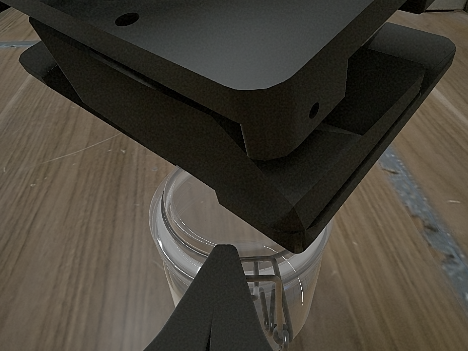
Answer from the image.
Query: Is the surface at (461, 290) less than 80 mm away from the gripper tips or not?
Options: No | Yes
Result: No
